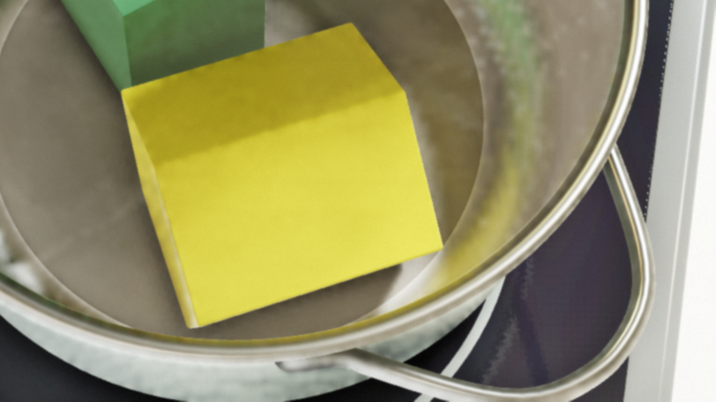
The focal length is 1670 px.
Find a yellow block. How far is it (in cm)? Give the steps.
Position in the image: (311, 137)
Edge pixels: (149, 211), (415, 133)
Apparent size = √((415 − 149)² + (211 − 133)²) = 277 px
Actual size ≈ 4.3 cm
Distance from the camera = focal length × actual size ÷ apparent size = 1670 × 4.3 ÷ 277 = 25.9 cm
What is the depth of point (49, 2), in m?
0.299
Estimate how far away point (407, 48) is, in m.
0.296
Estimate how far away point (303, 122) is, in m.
0.245
